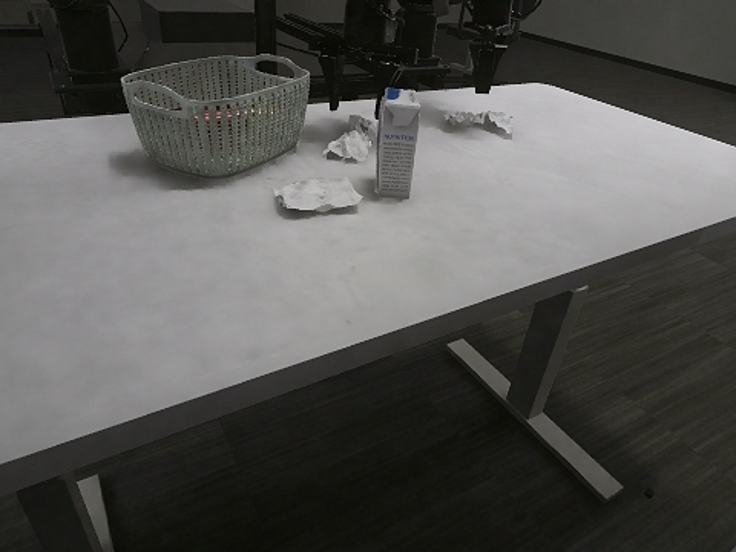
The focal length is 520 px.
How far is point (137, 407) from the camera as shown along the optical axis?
1.040 ft

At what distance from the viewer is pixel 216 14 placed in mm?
1262

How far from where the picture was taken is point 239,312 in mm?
401

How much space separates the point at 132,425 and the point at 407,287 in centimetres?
23.5

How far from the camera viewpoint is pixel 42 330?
14.48 inches

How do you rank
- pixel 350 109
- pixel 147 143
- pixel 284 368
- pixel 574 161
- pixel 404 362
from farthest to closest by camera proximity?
pixel 404 362 → pixel 350 109 → pixel 574 161 → pixel 147 143 → pixel 284 368

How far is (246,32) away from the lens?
1.317 metres

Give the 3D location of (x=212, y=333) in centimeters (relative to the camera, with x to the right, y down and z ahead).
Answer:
(-11.3, 4.2, 37.8)

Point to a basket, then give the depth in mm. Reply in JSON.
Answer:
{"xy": [155, 131], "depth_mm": 577}

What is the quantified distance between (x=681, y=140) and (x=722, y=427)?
869mm

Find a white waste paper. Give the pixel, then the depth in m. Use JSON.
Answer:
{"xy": [321, 187], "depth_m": 0.578}

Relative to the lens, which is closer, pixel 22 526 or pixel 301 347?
pixel 301 347

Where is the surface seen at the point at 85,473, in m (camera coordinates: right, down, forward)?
(-0.598, 0.416, 1.101)

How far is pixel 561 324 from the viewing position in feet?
3.639

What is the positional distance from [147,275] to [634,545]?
1.103 meters

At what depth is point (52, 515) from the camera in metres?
0.653

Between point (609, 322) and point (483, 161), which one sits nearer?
point (483, 161)

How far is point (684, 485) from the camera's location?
118.1 cm

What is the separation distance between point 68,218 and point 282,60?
0.351 m

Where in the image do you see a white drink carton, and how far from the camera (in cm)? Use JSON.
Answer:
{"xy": [402, 115], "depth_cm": 54.1}
